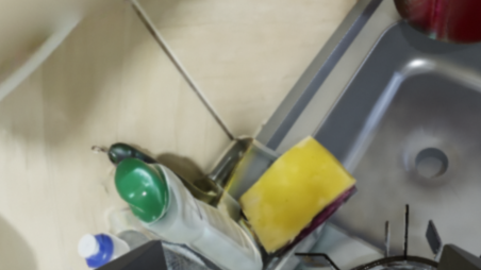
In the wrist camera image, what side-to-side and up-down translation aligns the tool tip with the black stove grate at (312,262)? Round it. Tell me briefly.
1 centimetre to the right and 15 centimetres down, roughly.
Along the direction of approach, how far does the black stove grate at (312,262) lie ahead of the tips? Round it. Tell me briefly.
Around 17 centimetres forward.
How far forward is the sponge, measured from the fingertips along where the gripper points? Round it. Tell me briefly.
Approx. 26 centimetres.
